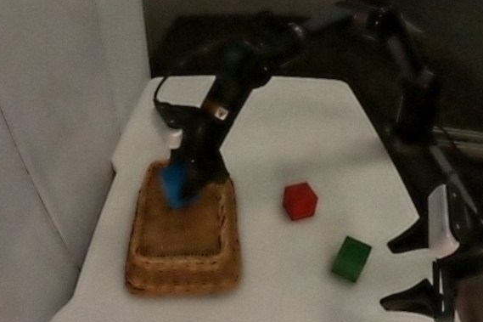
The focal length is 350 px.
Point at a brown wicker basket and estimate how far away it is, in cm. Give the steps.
Location: (193, 217)
Opposite edges: (131, 228), (238, 228)
Size in the image = 238 - 131 = 107 px
True size ≈ 19.3 cm
Distance = focal length × true size / size in the image = 350 × 19.3 / 107 = 63.1 cm
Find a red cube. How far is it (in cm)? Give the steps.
Location: (303, 199)
Opposite edges: (295, 184), (304, 219)
Size in the image = √((304 - 295)² + (219 - 184)²) = 36 px
True size ≈ 6.9 cm
Distance = focal length × true size / size in the image = 350 × 6.9 / 36 = 67.1 cm
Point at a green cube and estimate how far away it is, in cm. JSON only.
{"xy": [357, 251], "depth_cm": 53.8}
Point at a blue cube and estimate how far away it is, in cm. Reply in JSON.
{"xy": [175, 178], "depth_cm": 54.2}
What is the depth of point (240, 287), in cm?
55.3
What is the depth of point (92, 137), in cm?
69.3
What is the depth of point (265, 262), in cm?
58.7
